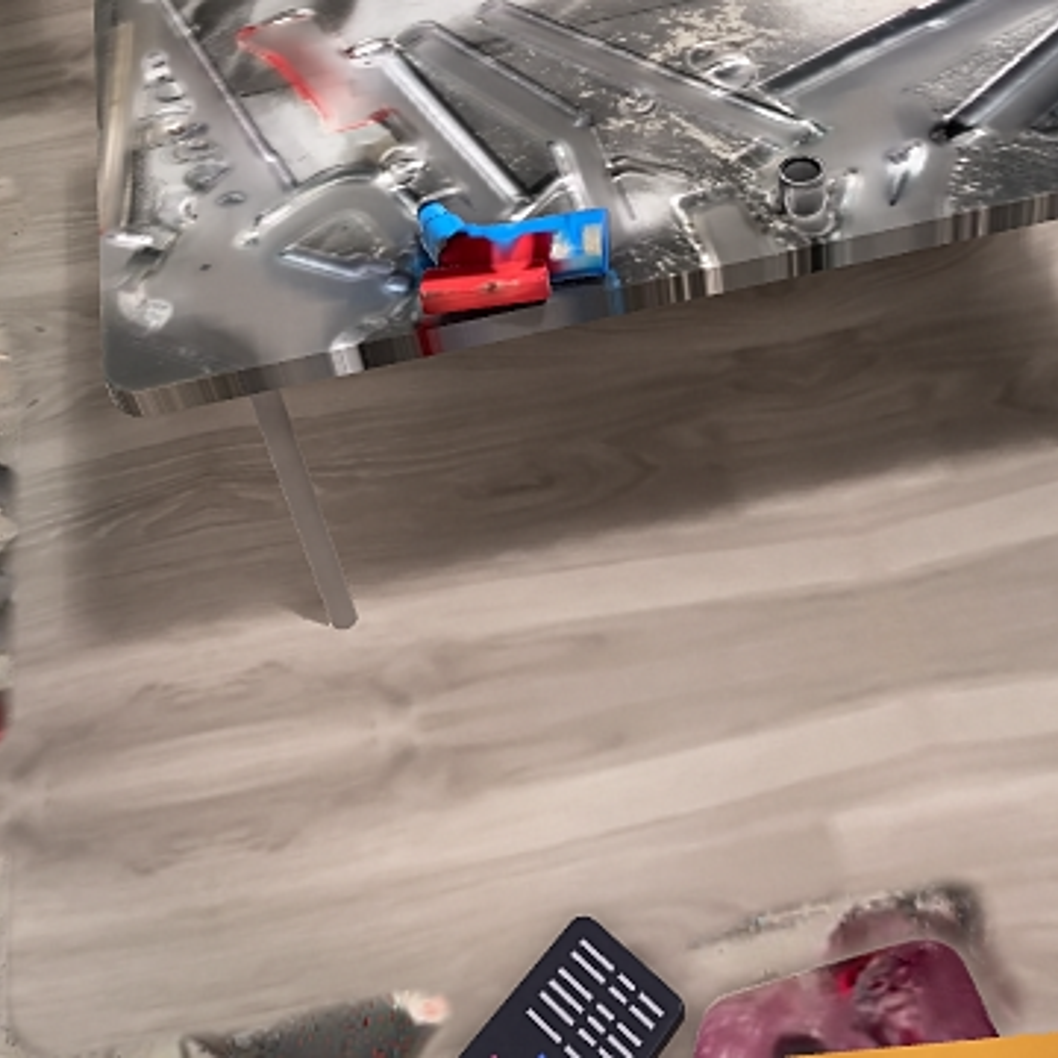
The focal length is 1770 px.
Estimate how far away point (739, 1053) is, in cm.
79.8
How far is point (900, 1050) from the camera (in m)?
0.552
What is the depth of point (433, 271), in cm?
80.6
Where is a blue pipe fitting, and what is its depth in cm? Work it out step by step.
Location: (524, 257)
Opposite edges: (432, 257), (610, 257)
Apparent size = 610 − 432 = 178 px
Physical size ≈ 8.2 cm
Distance = focal length × physical size ÷ apparent size = 1770 × 8.2 ÷ 178 = 81.5 cm
